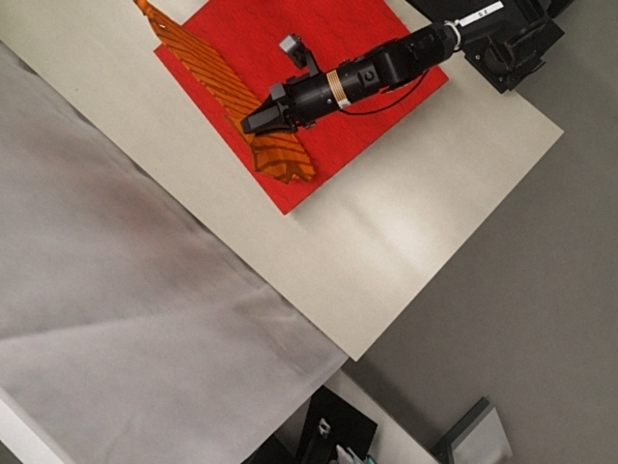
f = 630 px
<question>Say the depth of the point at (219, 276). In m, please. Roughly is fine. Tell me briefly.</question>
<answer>The point at (219, 276) sits 1.3 meters from the camera.</answer>
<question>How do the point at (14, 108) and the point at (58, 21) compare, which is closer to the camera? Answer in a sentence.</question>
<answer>Between the point at (14, 108) and the point at (58, 21), the one that comes first in depth is the point at (14, 108).</answer>
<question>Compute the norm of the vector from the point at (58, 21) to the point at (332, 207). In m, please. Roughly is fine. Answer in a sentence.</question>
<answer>A straight line from the point at (58, 21) to the point at (332, 207) would be 0.8 meters long.</answer>
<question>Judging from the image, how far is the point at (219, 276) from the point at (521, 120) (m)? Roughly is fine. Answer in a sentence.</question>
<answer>The actual distance between the point at (219, 276) and the point at (521, 120) is close to 0.8 meters.</answer>
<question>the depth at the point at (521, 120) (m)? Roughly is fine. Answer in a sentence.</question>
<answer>The point at (521, 120) has a depth from the camera of 1.4 meters.</answer>
